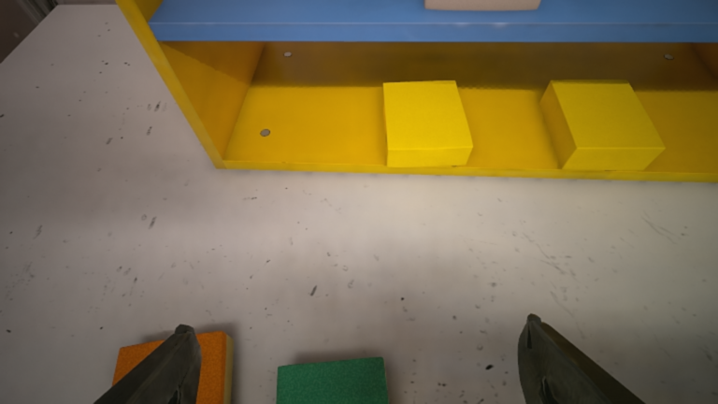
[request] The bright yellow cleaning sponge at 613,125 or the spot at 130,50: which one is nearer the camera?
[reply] bright yellow cleaning sponge at 613,125
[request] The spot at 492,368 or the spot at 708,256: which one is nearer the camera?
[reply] spot at 492,368
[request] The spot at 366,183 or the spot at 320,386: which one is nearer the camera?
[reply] spot at 320,386
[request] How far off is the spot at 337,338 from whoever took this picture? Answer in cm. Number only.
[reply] 24.8
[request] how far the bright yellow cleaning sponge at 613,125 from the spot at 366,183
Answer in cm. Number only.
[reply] 21.2
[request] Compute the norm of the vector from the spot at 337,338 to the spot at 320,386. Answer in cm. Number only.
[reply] 4.0
